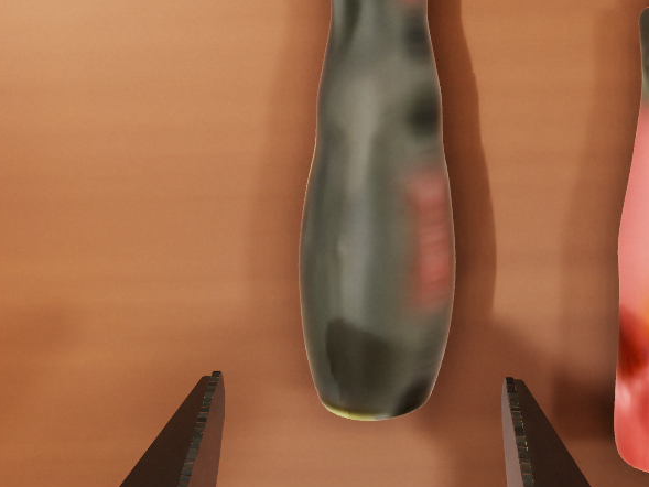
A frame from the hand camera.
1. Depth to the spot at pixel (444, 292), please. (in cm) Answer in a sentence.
In camera coordinates, the spot at pixel (444, 292) has a depth of 18.5 centimetres.
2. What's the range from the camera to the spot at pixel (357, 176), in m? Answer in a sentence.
The estimated depth of the spot at pixel (357, 176) from the camera is 0.179 metres.
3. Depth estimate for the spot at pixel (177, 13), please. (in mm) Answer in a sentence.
The spot at pixel (177, 13) appears at a camera distance of 196 millimetres.
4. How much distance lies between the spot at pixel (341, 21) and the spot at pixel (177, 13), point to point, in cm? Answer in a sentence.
The distance separating the spot at pixel (341, 21) and the spot at pixel (177, 13) is roughly 3.1 centimetres.
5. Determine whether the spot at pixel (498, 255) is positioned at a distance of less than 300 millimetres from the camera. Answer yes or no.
yes
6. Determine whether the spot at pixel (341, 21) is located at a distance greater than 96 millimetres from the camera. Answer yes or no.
yes
